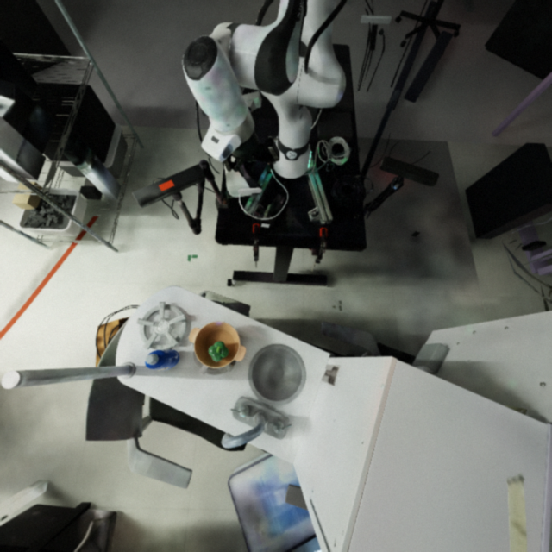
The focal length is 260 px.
check: width of the sink bowl at column 271, row 379 < 300 millimeters? Answer: Yes
How much distance separates the camera from the blue bottle at column 172, row 361, in millimeters? Answer: Around 685 millimeters
How far is the tap spout at column 259, row 428 from me, looking through this camera, in millimeters? Answer: Around 572 millimeters
